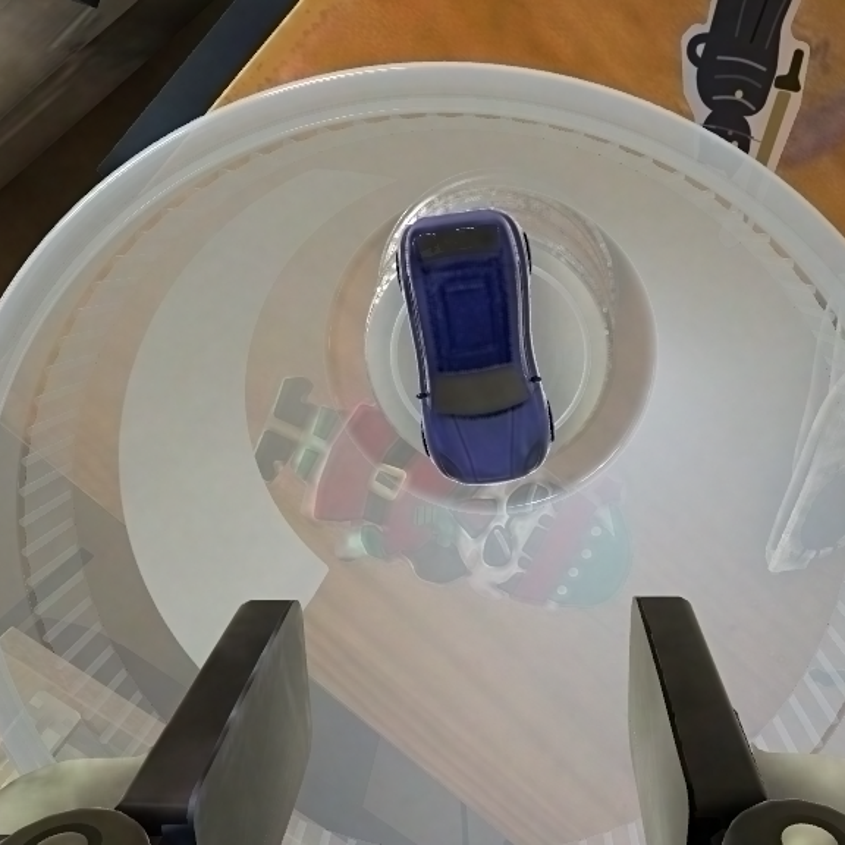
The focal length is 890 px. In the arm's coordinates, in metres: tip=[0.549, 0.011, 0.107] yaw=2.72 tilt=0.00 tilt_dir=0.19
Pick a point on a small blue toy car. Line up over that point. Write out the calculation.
Small blue toy car: at (471, 443)
Spot straight below the gripper: (494, 420)
Offset right in the picture: about -0.006 m
Offset up in the picture: about -0.006 m
Picture right, in the arm's axes = (cos(yaw), sin(yaw)) = (cos(2.72), sin(2.72)) = (-0.912, 0.409)
Picture up, in the arm's axes = (-sin(yaw), cos(yaw)) = (-0.409, -0.912)
Move = offset right * picture right + offset up * picture up = -0.006 * (-0.912, 0.409) + (-0.006) * (-0.409, -0.912) = (0.008, 0.003) m
Target = tip + move = (0.549, 0.011) + (0.008, 0.003) = (0.557, 0.014) m
Distance to move = sqrt(0.008^2 + 0.003^2) = 0.009 m
Lined up to begin with (within 0.02 m)? 0.009 < 0.02, so yes
